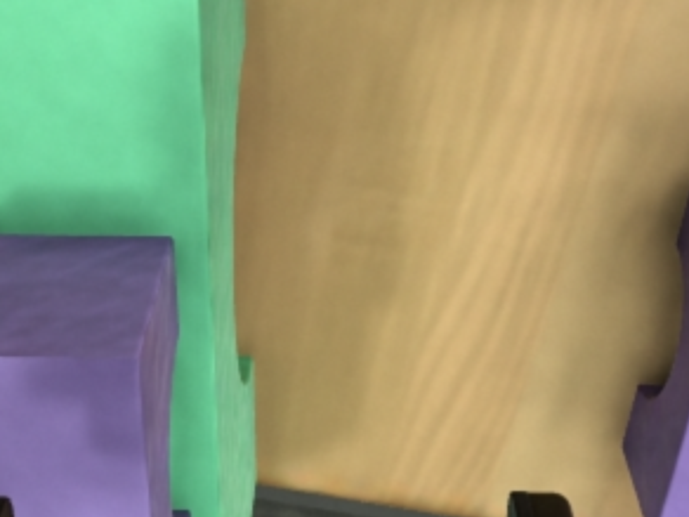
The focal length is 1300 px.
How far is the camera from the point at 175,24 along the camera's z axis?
0.195 m

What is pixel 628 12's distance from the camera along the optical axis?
27.0 cm

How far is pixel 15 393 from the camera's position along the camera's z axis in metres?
0.181

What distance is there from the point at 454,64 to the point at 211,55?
0.261 ft

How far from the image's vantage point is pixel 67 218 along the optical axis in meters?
0.210

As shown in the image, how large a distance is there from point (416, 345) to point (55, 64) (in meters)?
0.135

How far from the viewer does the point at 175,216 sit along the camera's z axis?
210 millimetres

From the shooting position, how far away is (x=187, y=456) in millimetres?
232

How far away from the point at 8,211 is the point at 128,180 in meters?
0.021

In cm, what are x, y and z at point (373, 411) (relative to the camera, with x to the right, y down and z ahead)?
(0.7, 3.7, 31.6)

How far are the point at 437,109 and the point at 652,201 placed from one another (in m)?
0.053

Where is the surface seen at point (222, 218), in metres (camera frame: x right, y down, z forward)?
(-0.022, -0.007, 0.233)

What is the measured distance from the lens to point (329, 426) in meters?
0.318

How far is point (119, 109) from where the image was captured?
0.661 feet

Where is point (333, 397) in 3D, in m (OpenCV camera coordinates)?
(-0.003, 0.034, 0.314)

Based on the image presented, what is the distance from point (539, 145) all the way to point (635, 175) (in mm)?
23

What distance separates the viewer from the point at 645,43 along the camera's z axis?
273mm
